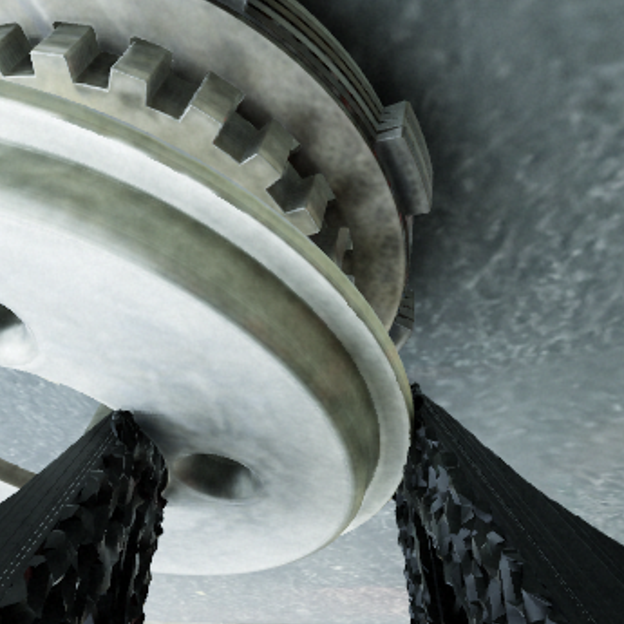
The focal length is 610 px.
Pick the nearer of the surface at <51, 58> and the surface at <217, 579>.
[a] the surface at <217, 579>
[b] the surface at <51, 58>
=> b
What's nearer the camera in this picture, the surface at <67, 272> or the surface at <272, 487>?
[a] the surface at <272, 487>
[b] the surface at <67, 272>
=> b
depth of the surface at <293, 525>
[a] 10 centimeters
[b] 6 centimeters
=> a
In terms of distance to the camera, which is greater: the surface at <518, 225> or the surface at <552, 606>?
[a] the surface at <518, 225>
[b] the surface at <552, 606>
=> a
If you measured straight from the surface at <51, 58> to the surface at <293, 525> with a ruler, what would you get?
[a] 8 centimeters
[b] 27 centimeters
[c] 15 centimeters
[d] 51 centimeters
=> a
